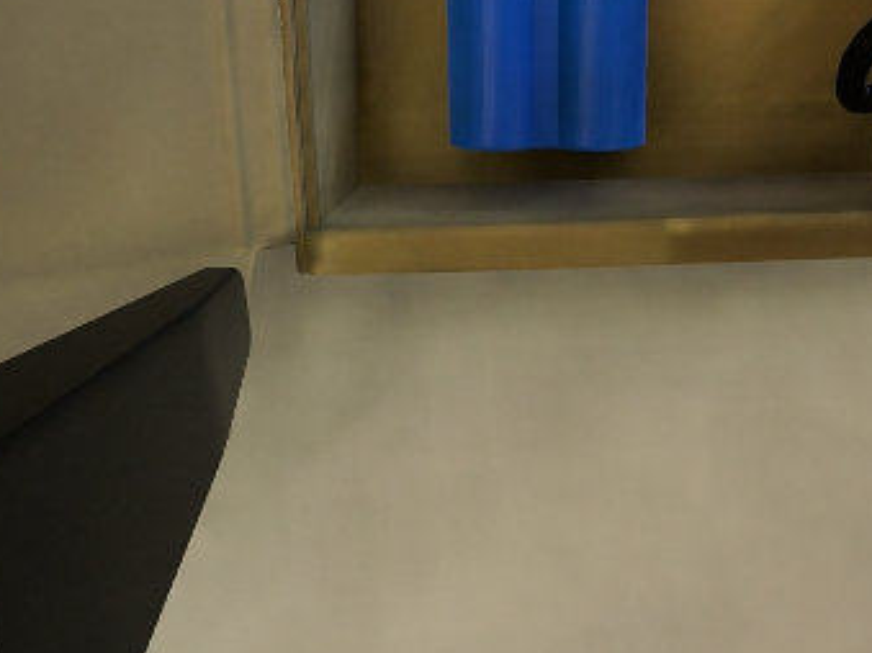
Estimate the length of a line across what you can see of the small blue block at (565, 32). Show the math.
True size ≈ 3.4 cm
Endpoints: (448, 32), (648, 32)
Apparent size = 648 - 448 = 200 px
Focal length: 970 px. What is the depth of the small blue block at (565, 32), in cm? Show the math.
Distance from the camera = focal length * true size / apparent size = 970 * 3.4 / 200 = 16.5 cm
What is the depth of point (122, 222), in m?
0.140
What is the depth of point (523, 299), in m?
0.207
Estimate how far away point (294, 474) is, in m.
0.218
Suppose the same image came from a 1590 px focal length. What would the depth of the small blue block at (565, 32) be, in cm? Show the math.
Distance from the camera = focal length * true size / apparent size = 1590 * 3.4 / 200 = 27.0 cm
